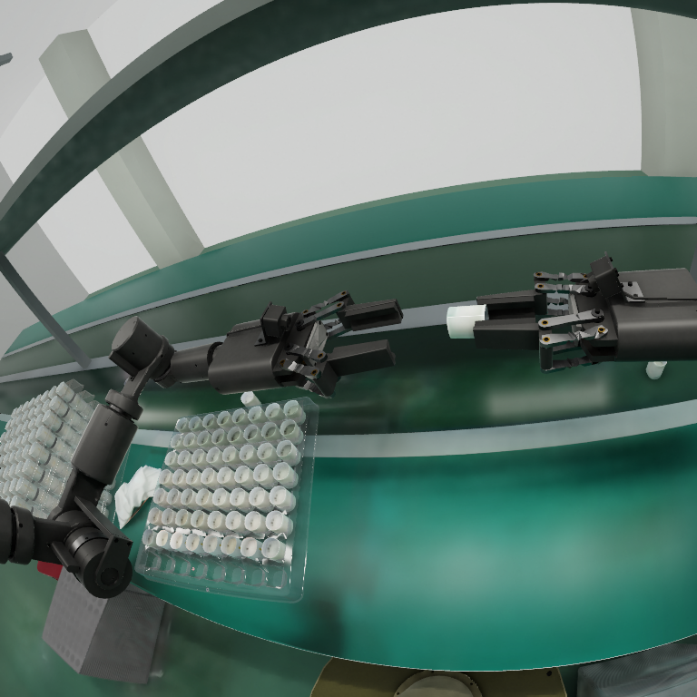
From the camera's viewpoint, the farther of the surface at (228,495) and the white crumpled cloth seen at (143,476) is the white crumpled cloth seen at (143,476).
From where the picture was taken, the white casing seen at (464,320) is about 306 millimetres away.
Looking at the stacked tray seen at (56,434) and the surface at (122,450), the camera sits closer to the surface at (122,450).
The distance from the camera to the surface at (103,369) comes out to 1042 millimetres.
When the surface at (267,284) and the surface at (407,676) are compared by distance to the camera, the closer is the surface at (407,676).
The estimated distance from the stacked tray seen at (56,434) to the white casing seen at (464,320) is 729 millimetres.
